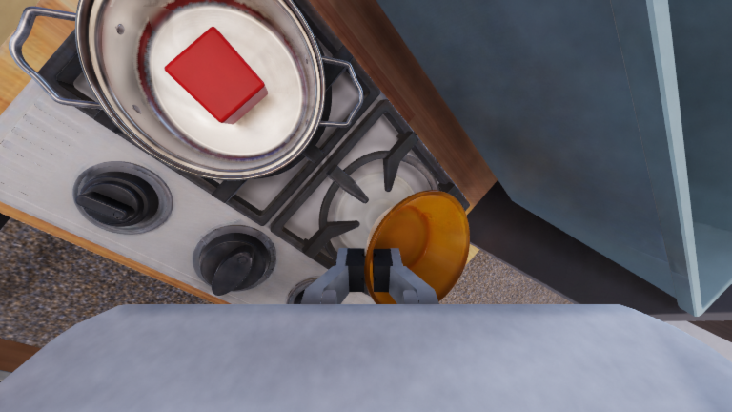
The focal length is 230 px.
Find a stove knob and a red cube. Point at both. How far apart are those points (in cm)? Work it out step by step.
Stove knob: pixel (137, 195), depth ≈ 14.2 cm
Red cube: pixel (227, 98), depth ≈ 11.0 cm
Gap across the image ≈ 8.7 cm
Depth gap = 14.2 - 11.0 = 3.2 cm
Distance = √(gap across the image² + depth gap²) = √(8.7² + 3.2²) = 9.3 cm
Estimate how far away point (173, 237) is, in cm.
16.6
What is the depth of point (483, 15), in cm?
8.1
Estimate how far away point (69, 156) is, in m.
0.136
